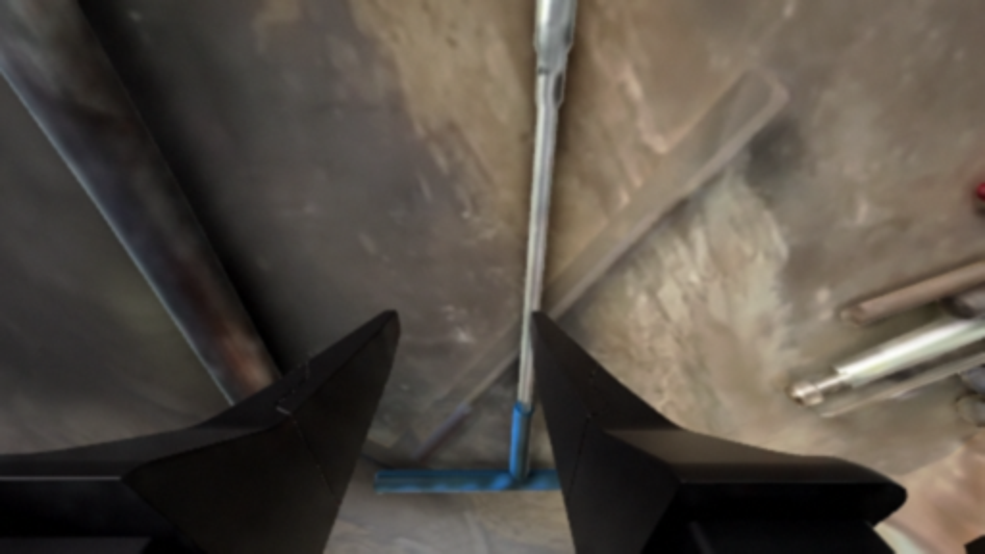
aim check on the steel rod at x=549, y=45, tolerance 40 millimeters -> No
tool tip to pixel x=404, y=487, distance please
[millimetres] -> 160 millimeters
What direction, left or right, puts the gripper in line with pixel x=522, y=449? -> Right
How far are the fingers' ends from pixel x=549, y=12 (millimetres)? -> 111 millimeters
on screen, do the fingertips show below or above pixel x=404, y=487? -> Above
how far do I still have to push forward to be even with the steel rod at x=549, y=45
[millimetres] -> 41 millimeters
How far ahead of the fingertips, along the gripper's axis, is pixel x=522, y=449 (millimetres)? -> 22 millimeters
